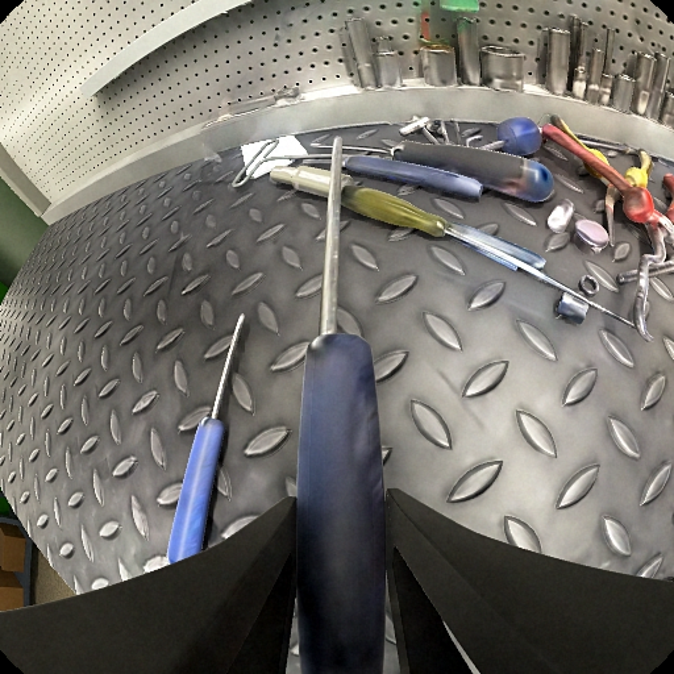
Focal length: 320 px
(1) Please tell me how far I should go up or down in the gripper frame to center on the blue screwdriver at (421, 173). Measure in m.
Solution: Shift 0.137 meters up.
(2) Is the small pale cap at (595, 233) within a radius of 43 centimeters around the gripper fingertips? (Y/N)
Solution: Y
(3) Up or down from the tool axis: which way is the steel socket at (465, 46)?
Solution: Go up.
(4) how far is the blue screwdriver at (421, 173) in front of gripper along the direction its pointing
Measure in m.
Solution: I'd say 0.140 meters.
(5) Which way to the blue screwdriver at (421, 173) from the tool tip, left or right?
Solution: Right, that's it.
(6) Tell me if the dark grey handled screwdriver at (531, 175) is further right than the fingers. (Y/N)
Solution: Y
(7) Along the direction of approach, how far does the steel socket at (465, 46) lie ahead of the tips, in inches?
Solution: 5.8 inches in the pointing direction.
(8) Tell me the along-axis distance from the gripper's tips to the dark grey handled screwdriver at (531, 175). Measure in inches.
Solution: 4.0 inches in the pointing direction.
